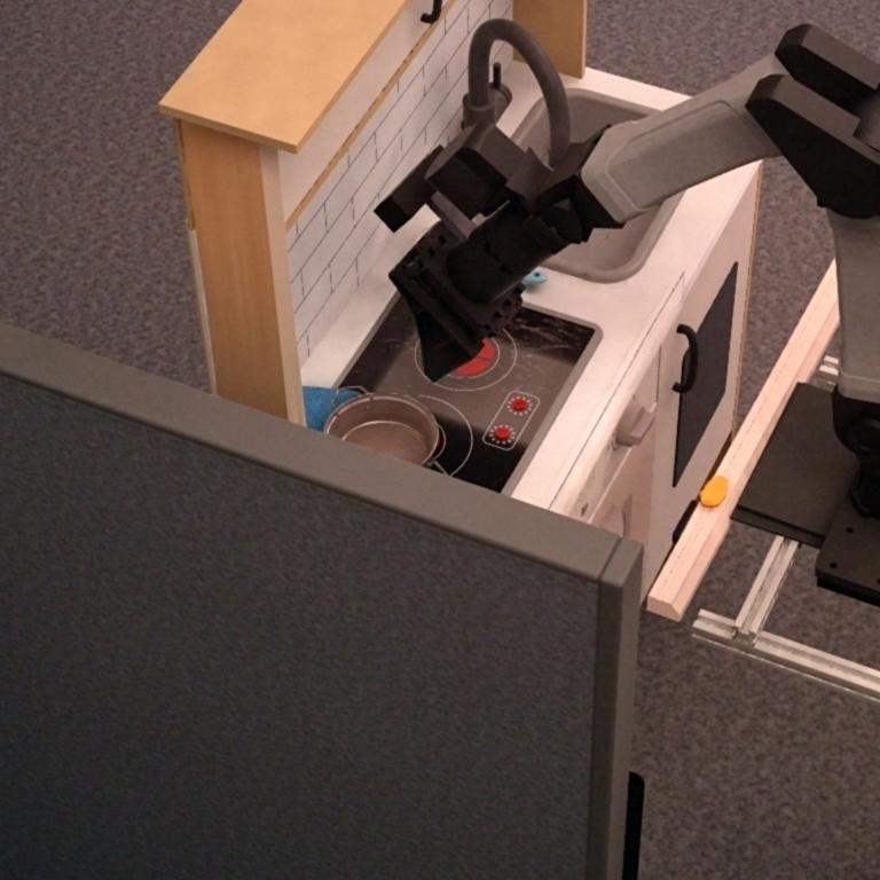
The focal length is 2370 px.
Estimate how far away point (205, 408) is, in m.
1.76
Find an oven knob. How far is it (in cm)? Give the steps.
Pixel: (636, 424)
Opposite edges: (623, 445), (644, 406)
Apparent span = sqrt((644 - 623)^2 + (445 - 406)^2) = 44 px
Real span: about 4.1 cm
Depth = focal length * real span / apparent span = 2370 * 4.1 / 44 = 220.8 cm
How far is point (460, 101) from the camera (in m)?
2.30
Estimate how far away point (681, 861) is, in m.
2.52
